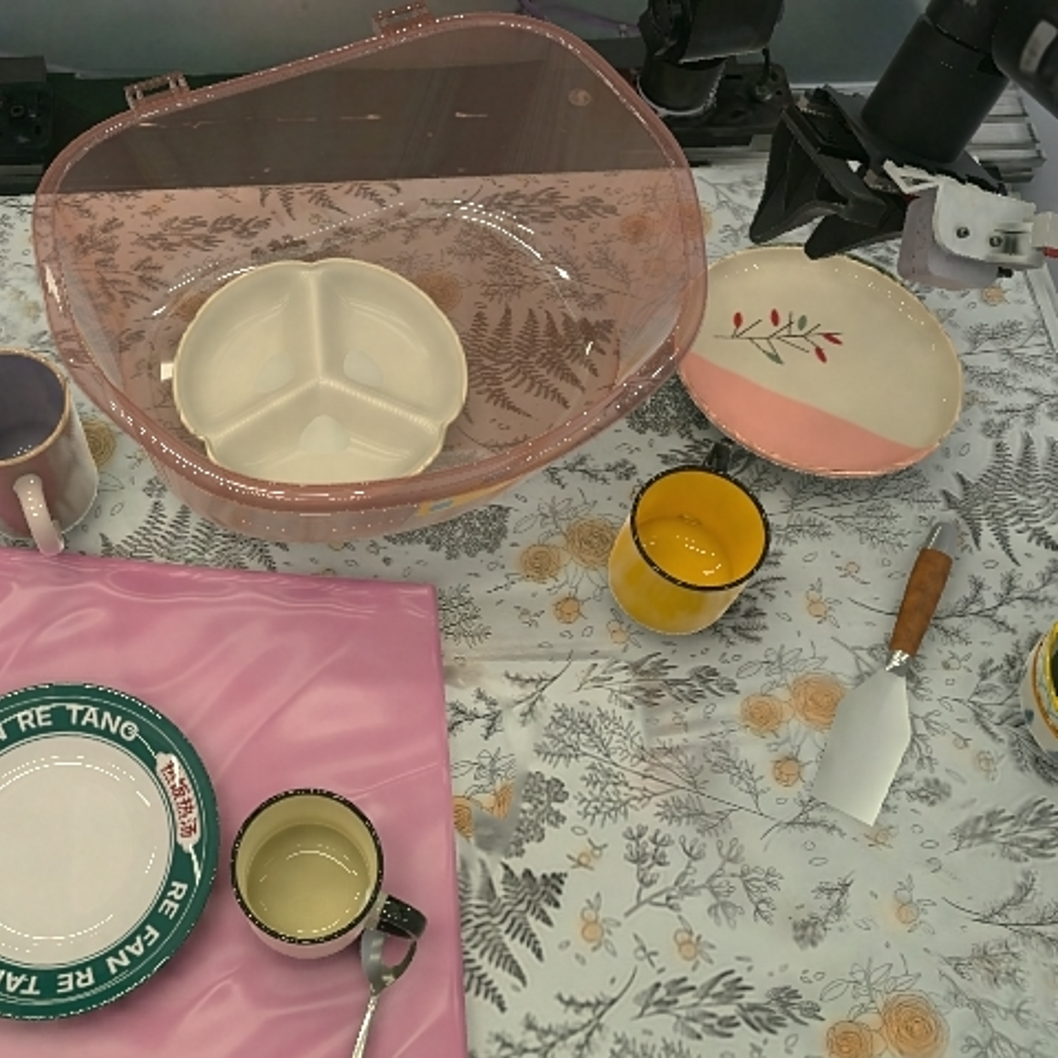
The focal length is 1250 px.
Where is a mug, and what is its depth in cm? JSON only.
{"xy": [1, 411], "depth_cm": 85.4}
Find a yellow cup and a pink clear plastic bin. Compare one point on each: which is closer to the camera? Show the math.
Yellow cup: pixel (686, 569), depth ≈ 86.4 cm
Pink clear plastic bin: pixel (474, 166), depth ≈ 97.8 cm
Compare the depths: 86.4 < 97.8
Answer: yellow cup
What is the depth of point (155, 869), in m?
0.764
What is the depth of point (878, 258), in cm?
99.2
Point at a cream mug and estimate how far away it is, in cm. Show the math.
Location: (296, 838)
Edge pixels: (268, 800), (350, 941)
Apparent span = √((350 − 268)² + (941 − 800)²) = 163 px
Real span ≈ 9.4 cm
Distance from the camera = focal length × real span ÷ apparent span = 1250 × 9.4 ÷ 163 = 72.1 cm
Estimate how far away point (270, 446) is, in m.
0.889
